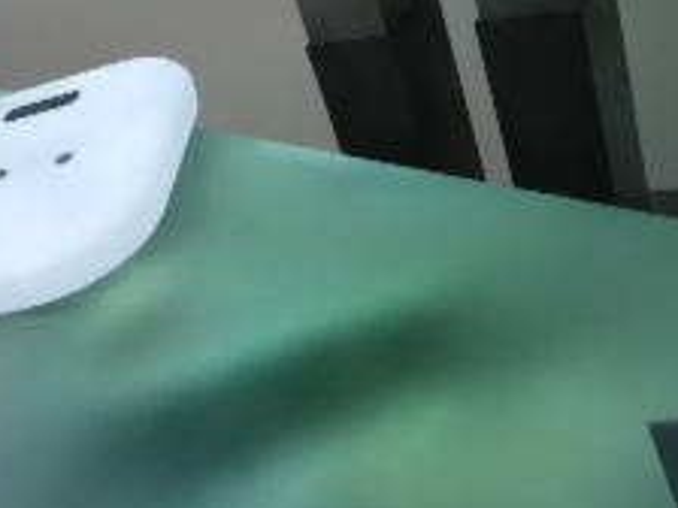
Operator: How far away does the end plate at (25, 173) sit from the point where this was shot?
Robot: 79 mm
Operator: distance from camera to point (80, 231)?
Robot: 68 mm
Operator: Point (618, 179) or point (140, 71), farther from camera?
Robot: point (618, 179)
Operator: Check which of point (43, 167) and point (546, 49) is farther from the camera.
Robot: point (546, 49)
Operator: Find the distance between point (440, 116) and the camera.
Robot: 571 mm
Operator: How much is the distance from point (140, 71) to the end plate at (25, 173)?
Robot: 18 mm
